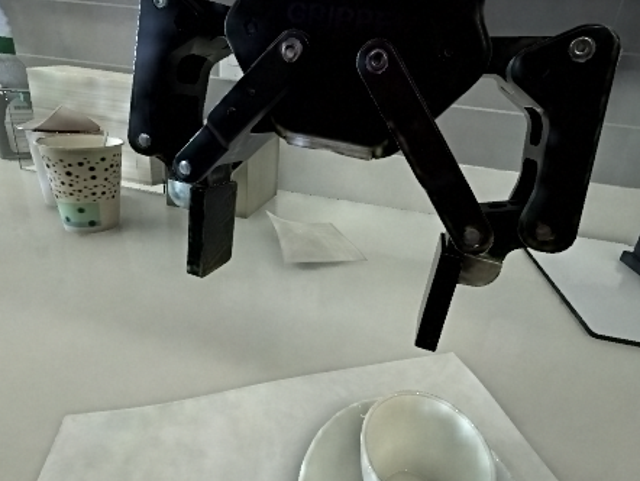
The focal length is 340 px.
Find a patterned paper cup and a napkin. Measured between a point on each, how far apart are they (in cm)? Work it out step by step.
Patterned paper cup: pixel (93, 184), depth: about 41.5 cm
Napkin: pixel (327, 249), depth: about 44.8 cm
Difference in the image plane: about 29.5 cm
Depth difference = 44.8 - 41.5 = 3.3 cm
Total distance = sqrt(difference in the image plane^2 + depth difference^2) = sqrt(29.5^2 + 3.3^2) = 29.7 cm
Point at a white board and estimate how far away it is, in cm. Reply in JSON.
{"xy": [639, 309], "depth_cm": 39.8}
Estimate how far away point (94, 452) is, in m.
0.193
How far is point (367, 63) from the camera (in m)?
0.094
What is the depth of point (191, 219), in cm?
13.1
